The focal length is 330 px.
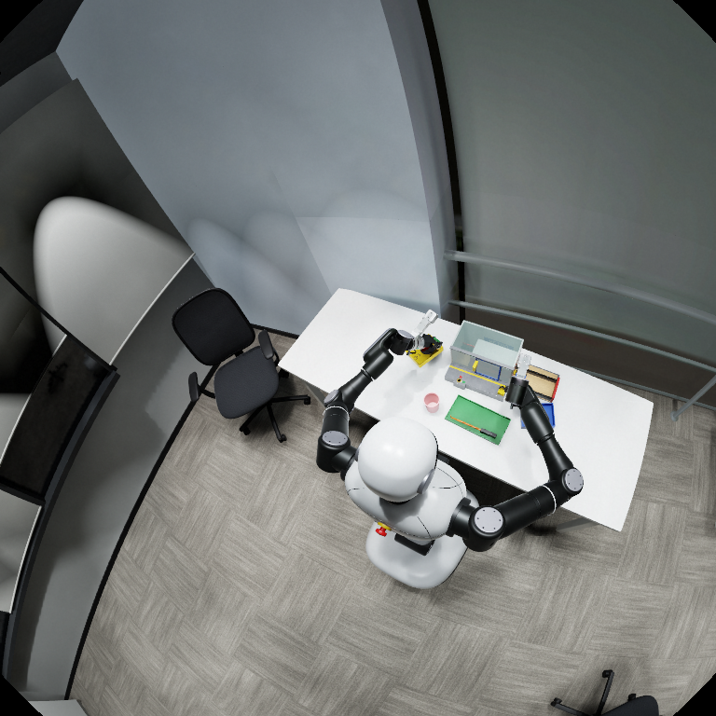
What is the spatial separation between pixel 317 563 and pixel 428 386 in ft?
4.39

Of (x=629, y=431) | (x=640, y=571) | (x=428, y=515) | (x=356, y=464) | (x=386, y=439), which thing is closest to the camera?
(x=386, y=439)

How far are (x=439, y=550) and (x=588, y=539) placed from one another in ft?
3.14

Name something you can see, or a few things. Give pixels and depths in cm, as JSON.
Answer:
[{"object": "tray", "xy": [470, 412], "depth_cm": 130.4}, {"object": "grey box", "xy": [476, 347], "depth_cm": 128.0}]

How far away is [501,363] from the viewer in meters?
1.21

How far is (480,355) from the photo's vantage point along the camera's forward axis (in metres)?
1.25

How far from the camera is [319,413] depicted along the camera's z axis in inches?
93.27

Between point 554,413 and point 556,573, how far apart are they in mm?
1078

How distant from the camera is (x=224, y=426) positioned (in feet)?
8.30

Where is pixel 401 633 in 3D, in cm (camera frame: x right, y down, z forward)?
(24.9, 158.3, 141.2)

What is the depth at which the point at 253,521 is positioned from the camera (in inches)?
79.69

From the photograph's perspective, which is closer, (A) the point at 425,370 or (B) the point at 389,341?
(B) the point at 389,341

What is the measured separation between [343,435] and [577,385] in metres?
1.06

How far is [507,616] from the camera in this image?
1306 mm

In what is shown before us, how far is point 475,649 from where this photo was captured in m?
1.25

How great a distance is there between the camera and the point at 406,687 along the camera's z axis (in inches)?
47.03

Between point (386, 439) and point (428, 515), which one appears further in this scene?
point (428, 515)

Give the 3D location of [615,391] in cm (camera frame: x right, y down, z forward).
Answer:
(114.5, 14.7, 114.2)
